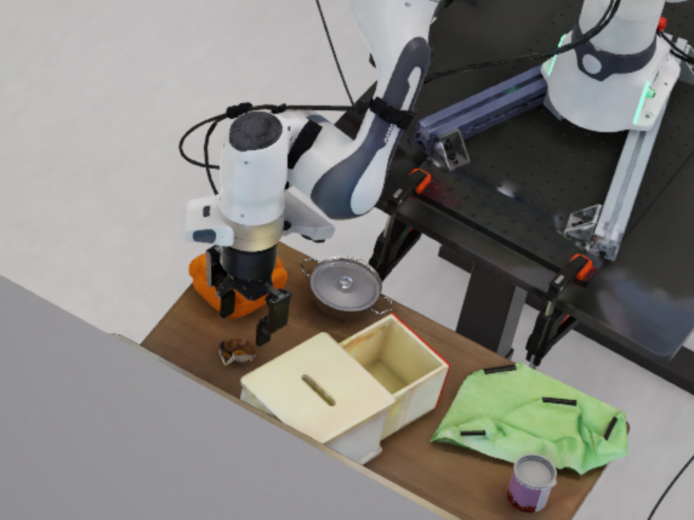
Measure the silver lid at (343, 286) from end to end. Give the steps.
Real size ≈ 9.7 cm
Endpoints: (310, 286), (378, 286)
Size in pixels = 378 − 310 = 68 px
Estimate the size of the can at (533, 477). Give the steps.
Real size ≈ 7.9 cm
Endpoints: (525, 511), (540, 454)
Size in pixels = √((540 − 525)² + (511 − 454)²) = 59 px
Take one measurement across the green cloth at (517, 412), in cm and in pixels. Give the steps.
Real size ≈ 24.2 cm
Endpoints: (456, 396), (627, 441)
Size in pixels = √((627 − 456)² + (441 − 396)²) = 177 px
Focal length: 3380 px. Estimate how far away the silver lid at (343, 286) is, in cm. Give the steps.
Depth = focal length × real size / size in pixels = 3380 × 9.7 / 68 = 482.1 cm
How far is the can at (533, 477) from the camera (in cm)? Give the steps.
Depth = focal length × real size / size in pixels = 3380 × 7.9 / 59 = 452.6 cm
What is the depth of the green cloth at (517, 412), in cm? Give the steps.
Depth = focal length × real size / size in pixels = 3380 × 24.2 / 177 = 462.1 cm
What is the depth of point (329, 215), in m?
4.401
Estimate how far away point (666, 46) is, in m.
4.941
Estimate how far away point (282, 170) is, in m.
4.380
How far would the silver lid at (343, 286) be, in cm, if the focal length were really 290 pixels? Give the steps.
Depth = focal length × real size / size in pixels = 290 × 9.7 / 68 = 41.4 cm
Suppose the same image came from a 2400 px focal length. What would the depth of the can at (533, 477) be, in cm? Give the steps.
Depth = focal length × real size / size in pixels = 2400 × 7.9 / 59 = 321.4 cm
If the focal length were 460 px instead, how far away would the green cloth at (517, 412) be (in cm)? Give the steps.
Depth = focal length × real size / size in pixels = 460 × 24.2 / 177 = 62.9 cm
